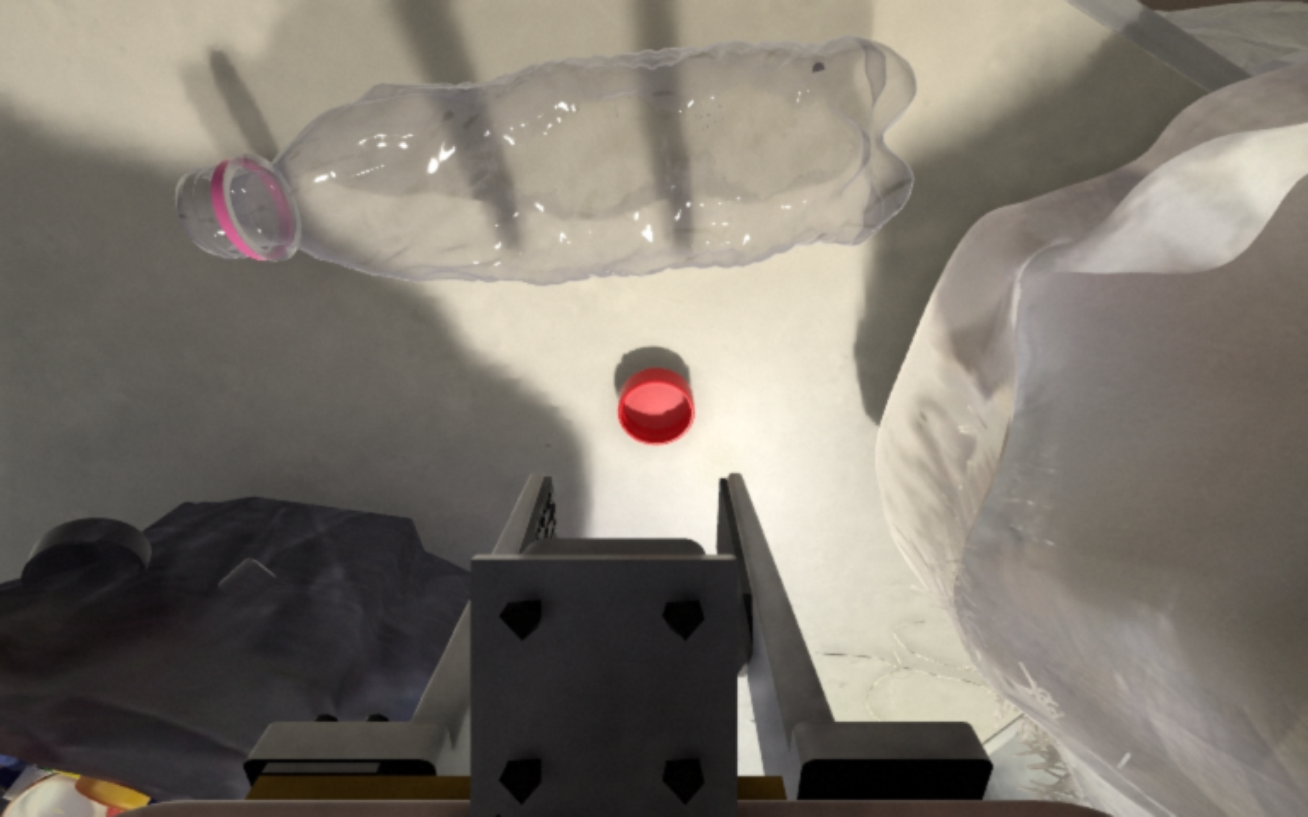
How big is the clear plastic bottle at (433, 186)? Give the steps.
True span ~ 19.3 cm
Edges: (178, 214), (883, 137)
Span in pixels = sqrt((883 - 178)**2 + (214 - 137)**2) = 709 px
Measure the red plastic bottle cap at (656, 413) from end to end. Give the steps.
True span ~ 3.3 cm
Edges: (656, 367), (656, 445)
Span in pixels = 445 - 367 = 78 px
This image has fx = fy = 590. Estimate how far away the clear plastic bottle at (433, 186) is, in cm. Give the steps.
Distance from the camera = focal length * true span / span in pixels = 590 * 19.3 / 709 = 16.1 cm
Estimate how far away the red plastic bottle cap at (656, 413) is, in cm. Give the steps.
Distance from the camera = focal length * true span / span in pixels = 590 * 3.3 / 78 = 25.0 cm
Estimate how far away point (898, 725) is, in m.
0.09
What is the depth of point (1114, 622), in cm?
25.1
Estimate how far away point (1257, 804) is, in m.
0.19
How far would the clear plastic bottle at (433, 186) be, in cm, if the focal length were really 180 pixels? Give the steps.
Distance from the camera = focal length * true span / span in pixels = 180 * 19.3 / 709 = 4.9 cm
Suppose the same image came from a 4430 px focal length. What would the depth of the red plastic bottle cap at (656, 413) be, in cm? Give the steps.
Distance from the camera = focal length * true span / span in pixels = 4430 * 3.3 / 78 = 187.4 cm
